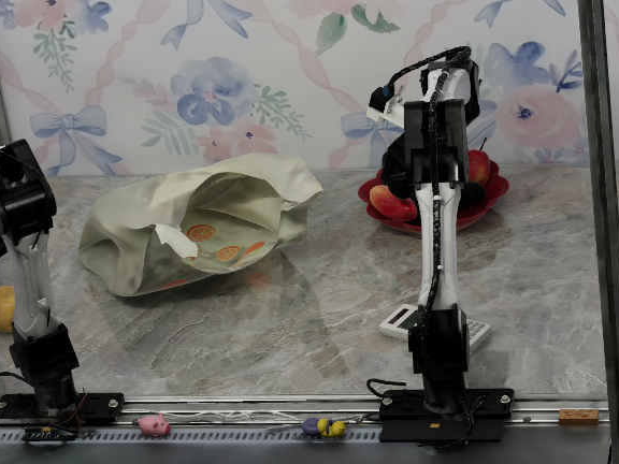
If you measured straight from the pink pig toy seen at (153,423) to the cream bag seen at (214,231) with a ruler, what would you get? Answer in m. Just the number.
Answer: 0.61
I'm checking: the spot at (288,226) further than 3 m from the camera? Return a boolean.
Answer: true
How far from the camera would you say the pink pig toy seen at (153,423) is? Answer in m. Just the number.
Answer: 4.14
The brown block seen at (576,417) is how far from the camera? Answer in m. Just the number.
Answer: 4.03
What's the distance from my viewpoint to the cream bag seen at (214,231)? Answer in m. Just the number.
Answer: 4.67
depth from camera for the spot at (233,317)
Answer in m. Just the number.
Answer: 4.43
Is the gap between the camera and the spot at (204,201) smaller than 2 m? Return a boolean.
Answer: false
